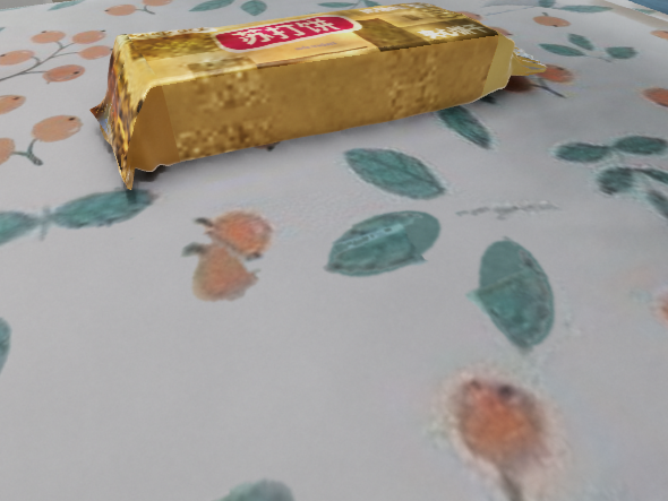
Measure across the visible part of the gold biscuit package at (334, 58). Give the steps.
True span ≈ 18.3 cm
Edges: (96, 119), (479, 21)
Apparent span = √((479 − 96)² + (119 − 21)²) = 395 px
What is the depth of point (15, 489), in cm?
10.0
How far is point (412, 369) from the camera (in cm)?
12.2
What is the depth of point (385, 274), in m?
0.147
